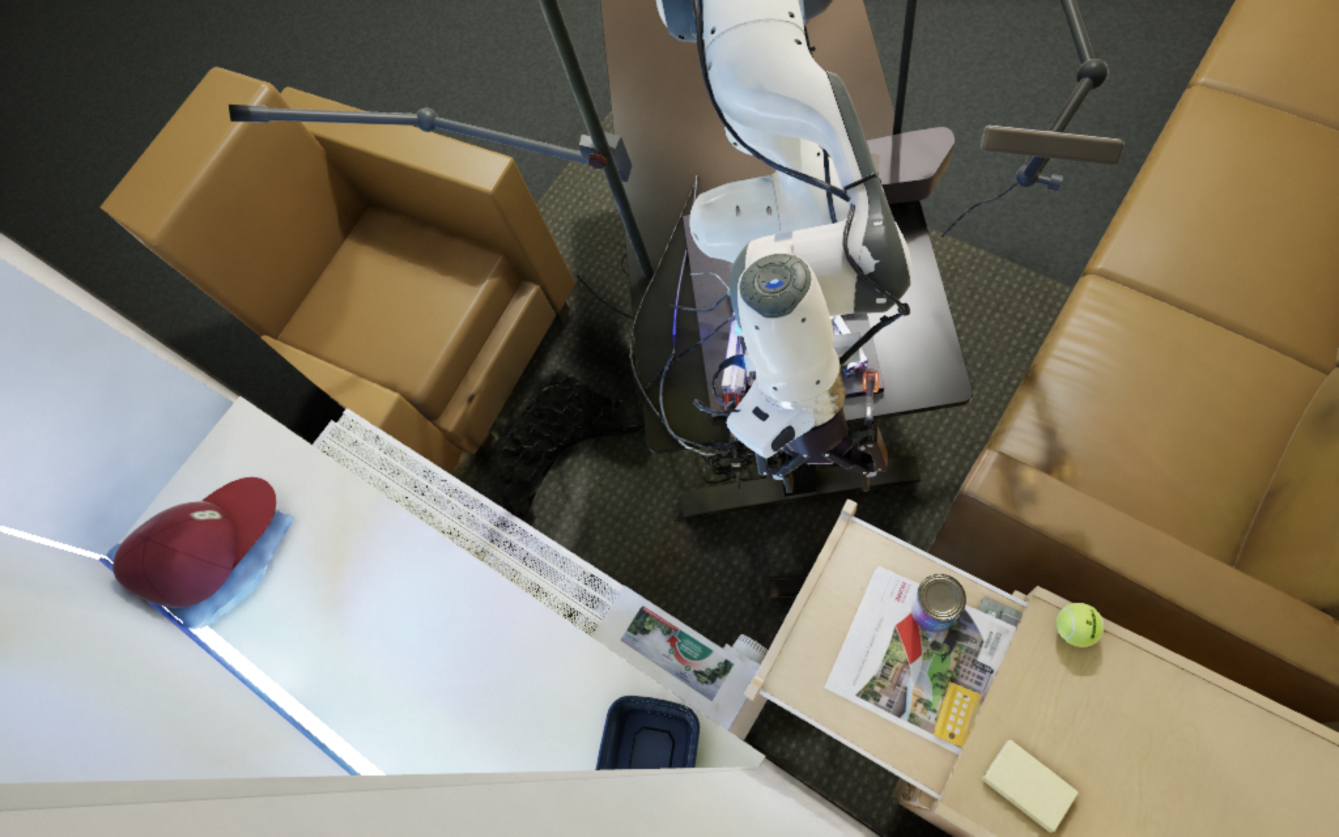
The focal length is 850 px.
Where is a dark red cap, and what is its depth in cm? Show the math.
Location: (216, 525)
Edge pixels: (179, 503), (220, 585)
Apparent span = √((220 - 179)² + (585 - 503)²) = 92 px
Actual span ≈ 17.2 cm
Depth = focal length · actual span / apparent span = 850 · 17.2 / 92 = 158.9 cm
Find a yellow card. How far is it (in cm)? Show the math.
Location: (953, 718)
Edge pixels: (946, 739), (966, 689)
Apparent span = √((966 - 946)² + (739 - 689)²) = 54 px
Actual span ≈ 8.6 cm
Depth = focal length · actual span / apparent span = 850 · 8.6 / 54 = 135.4 cm
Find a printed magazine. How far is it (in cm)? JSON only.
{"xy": [912, 671], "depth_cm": 140.1}
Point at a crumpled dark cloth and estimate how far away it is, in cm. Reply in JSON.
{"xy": [559, 430], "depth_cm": 244.5}
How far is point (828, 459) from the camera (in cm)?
99.4
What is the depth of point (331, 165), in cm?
218.4
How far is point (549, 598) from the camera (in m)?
1.644
